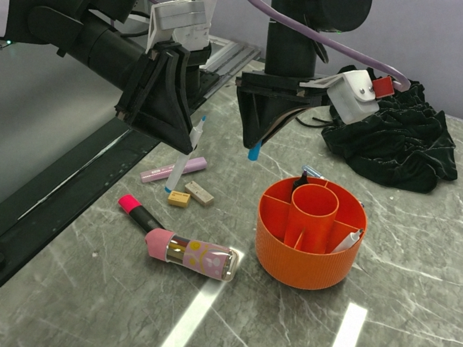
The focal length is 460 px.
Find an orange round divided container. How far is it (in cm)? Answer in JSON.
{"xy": [293, 256], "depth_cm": 58.8}
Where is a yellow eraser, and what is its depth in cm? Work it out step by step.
Location: (178, 199)
Endpoints: (168, 196), (189, 201)
Apparent size = √((189 - 168)² + (201 - 196)²) = 22 px
True size ≈ 3.5 cm
Distance = focal length · true size / apparent size = 460 · 3.5 / 22 = 73.2 cm
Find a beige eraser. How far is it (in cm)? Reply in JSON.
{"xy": [193, 187], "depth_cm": 77.9}
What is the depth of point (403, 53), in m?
1.026
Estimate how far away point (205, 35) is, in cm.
85.2
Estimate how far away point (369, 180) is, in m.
0.832
